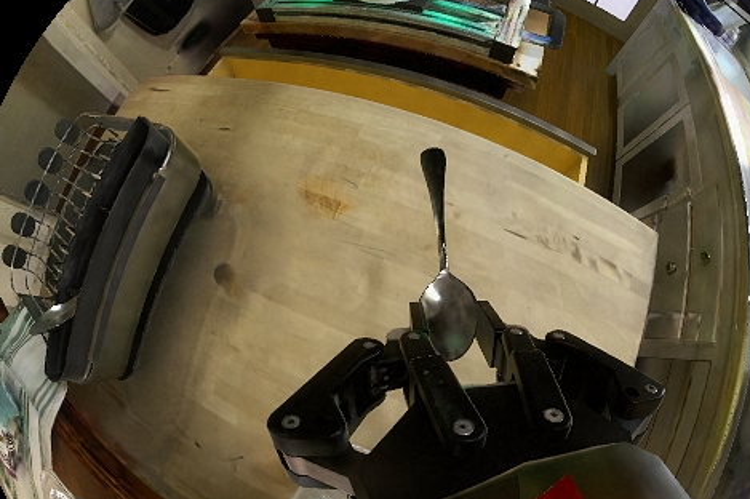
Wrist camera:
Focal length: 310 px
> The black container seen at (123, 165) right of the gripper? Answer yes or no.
no
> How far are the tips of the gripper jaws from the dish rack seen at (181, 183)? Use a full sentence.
From the end effector fingertips to the dish rack seen at (181, 183) it is 325 mm.
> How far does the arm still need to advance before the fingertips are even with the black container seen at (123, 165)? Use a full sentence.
Looking down the gripper's axis, the fingertips are behind the black container seen at (123, 165) by 110 mm.
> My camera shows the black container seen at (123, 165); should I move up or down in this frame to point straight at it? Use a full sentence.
In the camera picture, the jaws need to travel toward the black container seen at (123, 165) by going up.
